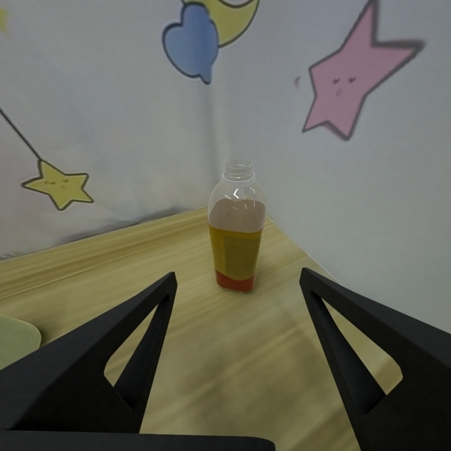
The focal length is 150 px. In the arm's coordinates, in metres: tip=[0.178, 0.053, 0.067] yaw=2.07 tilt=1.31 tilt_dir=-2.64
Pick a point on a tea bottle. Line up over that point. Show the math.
Tea bottle: at (234, 258)
Where the gripper would land: (235, 329)
Offset right in the image ≈ 0.001 m
Offset up in the image ≈ 0.045 m
Image right, in the arm's axes = (cos(yaw), sin(yaw)) = (cos(2.07), sin(2.07)) = (-0.479, 0.878)
Image up, in the arm's axes = (-sin(yaw), cos(yaw)) = (-0.878, -0.479)
Move = offset right × image right + offset up × image up = 0.001 × (-0.479, 0.878) + 0.045 × (-0.878, -0.479) = (-0.040, -0.021) m
New position = tip + move = (0.178, 0.053) + (-0.040, -0.021) = (0.138, 0.032) m
Distance to move = √((-0.040)² + (-0.021)²) = 0.045 m
Already lined up (within 0.02 m)? 0.045 ≥ 0.02, so no
